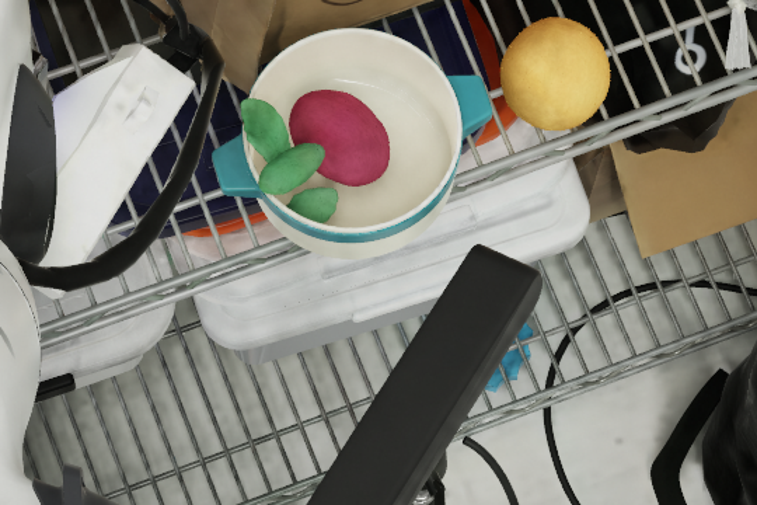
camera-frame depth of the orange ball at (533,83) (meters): 1.8
